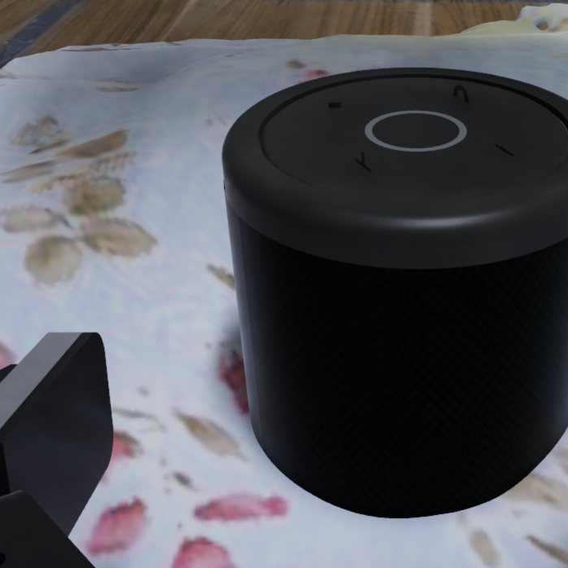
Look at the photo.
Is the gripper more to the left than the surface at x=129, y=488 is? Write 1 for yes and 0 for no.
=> 0
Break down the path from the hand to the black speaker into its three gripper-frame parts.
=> 0.9 cm to the right, 0.1 cm up and 2.2 cm forward
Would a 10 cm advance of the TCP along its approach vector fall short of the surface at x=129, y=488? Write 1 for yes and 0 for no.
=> 0
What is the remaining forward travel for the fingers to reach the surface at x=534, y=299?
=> about 2.8 cm
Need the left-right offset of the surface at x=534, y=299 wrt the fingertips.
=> 2.8 cm to the right
